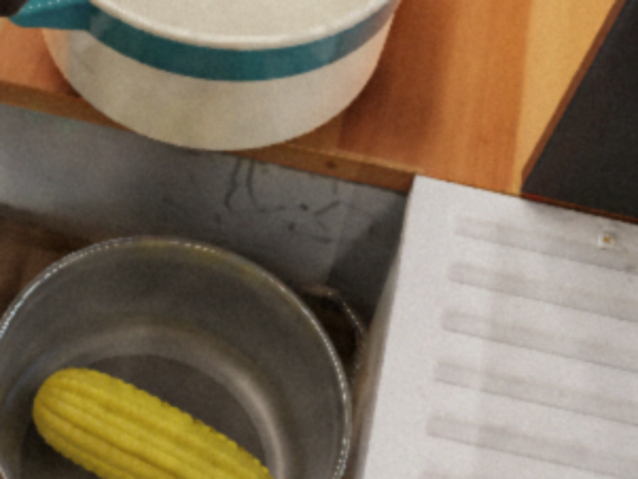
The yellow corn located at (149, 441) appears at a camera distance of 44 cm.
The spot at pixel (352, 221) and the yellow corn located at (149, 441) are 11 cm apart.
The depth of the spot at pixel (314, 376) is 46 cm.
